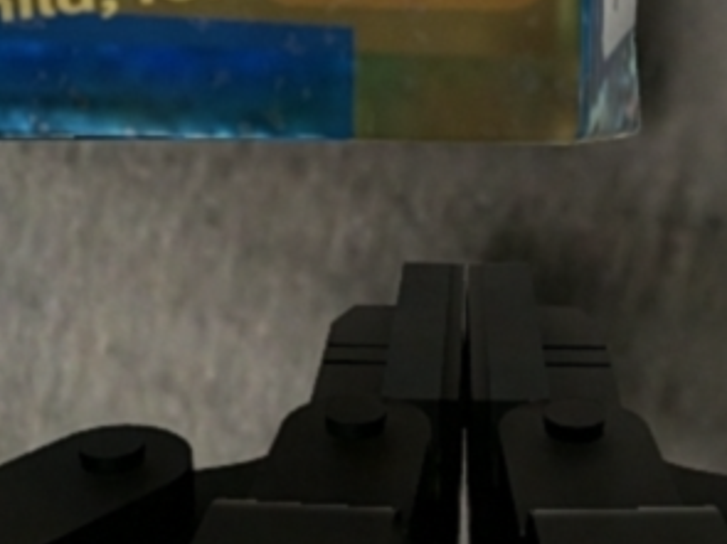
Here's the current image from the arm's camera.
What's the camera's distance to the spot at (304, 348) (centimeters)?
Approximately 18.1 centimeters.
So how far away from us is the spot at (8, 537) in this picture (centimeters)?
It's 10.1 centimeters away.
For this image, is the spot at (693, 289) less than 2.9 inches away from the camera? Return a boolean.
false
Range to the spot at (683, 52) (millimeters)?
155 millimeters from the camera.
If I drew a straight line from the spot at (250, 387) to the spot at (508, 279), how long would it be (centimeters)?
About 4.9 centimeters apart.
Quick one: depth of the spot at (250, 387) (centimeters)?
That's 18.5 centimeters.
